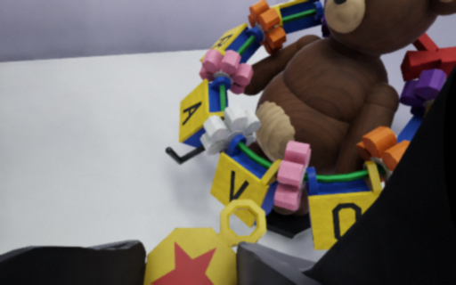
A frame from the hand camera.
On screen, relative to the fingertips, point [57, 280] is lower.
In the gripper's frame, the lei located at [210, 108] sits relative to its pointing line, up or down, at 0.4 inches up.
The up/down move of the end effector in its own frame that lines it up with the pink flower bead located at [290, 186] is 0.7 inches down.
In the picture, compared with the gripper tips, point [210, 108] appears higher.
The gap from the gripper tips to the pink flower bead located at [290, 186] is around 3.2 inches.
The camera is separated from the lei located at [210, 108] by 8.7 inches.
